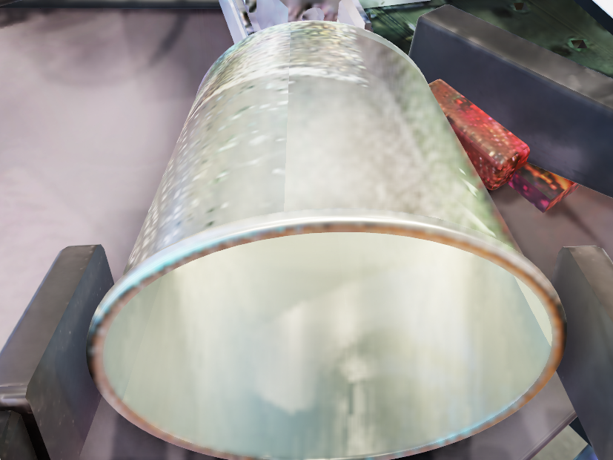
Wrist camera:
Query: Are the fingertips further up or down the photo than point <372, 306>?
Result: In the photo, the fingertips appear further up.
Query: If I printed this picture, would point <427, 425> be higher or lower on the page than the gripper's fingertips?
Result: In the picture, point <427, 425> appears lower than the gripper's fingertips.
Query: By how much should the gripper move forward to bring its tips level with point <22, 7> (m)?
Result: Close to 0.107 metres.
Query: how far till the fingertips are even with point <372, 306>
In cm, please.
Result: Still 0.7 centimetres.
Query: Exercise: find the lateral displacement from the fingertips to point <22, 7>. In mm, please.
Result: My estimate is 99 millimetres to the left.
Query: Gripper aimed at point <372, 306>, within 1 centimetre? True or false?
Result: false
